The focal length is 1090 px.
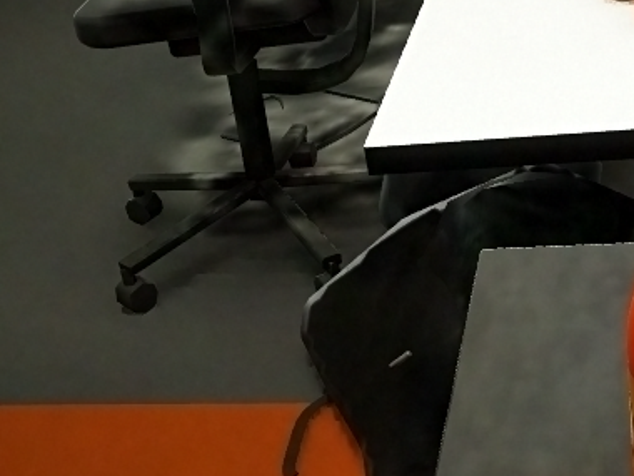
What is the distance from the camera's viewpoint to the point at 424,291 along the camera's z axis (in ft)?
4.656

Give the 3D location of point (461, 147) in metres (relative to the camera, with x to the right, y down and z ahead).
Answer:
(0.098, -0.061, 0.737)

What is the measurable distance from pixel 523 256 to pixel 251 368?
1.333 m

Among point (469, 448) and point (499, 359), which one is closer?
point (469, 448)

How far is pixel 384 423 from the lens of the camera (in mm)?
1382

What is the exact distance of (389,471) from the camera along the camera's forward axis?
1.327 meters

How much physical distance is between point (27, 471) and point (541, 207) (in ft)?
2.779

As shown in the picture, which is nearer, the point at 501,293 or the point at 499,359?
the point at 499,359

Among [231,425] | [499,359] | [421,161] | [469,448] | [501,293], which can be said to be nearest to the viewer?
[469,448]

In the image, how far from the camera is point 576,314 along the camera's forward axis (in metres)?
0.366

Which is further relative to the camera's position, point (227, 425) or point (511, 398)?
point (227, 425)

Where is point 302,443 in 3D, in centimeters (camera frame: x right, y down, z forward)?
(-2.0, 28.7, 151.8)

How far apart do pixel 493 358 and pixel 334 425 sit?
1.209 m

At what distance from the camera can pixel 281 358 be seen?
172.0cm

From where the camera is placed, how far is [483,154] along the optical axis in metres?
0.736

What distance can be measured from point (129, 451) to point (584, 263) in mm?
1276

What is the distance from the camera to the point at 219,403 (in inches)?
64.81

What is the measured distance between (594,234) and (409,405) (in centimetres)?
33.2

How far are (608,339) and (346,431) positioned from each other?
47.15 inches

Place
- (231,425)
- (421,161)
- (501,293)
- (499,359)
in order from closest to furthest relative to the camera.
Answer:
(499,359) < (501,293) < (421,161) < (231,425)

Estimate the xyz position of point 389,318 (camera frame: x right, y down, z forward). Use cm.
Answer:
(9.9, 10.9, 146.9)

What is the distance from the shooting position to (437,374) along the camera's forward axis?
1315 mm

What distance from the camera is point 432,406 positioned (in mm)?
1296
